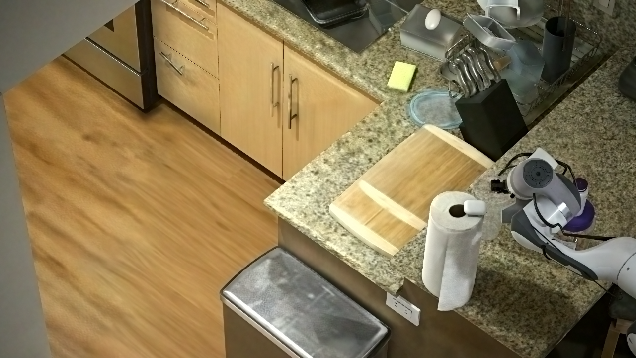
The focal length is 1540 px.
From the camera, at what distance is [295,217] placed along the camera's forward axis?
4.421m

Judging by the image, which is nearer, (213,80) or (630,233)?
(630,233)

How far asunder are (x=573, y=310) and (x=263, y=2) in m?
1.574

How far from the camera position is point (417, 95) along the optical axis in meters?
4.740

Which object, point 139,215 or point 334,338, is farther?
point 139,215

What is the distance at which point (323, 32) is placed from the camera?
493.5 cm

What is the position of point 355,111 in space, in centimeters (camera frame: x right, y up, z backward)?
(11.9, 21.9, -496.3)

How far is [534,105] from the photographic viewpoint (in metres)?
4.677

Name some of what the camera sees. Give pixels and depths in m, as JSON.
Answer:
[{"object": "dishes", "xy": [482, 26], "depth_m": 4.789}, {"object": "white paper towel roll", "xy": [444, 248], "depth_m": 3.940}, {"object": "black cup", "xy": [552, 45], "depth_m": 4.675}, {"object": "knife block", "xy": [500, 114], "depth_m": 4.508}]

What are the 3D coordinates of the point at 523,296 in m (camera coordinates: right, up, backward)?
(0.548, -0.314, -4.104)

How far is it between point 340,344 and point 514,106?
0.879m

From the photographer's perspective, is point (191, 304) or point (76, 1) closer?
point (76, 1)

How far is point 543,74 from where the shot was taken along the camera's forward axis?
478.2 centimetres

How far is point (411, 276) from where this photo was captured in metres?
4.149

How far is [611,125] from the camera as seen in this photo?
4.530m

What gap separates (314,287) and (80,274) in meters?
1.157

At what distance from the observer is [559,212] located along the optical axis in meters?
3.589

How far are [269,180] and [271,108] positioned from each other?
18.51 inches
